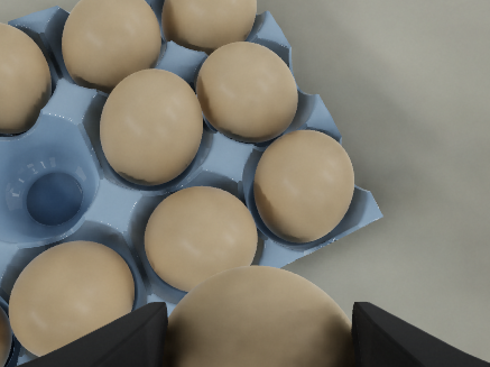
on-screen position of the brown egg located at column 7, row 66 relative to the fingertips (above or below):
Above.
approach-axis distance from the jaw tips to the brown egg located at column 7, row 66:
131 mm.
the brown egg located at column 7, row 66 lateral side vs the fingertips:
Left.
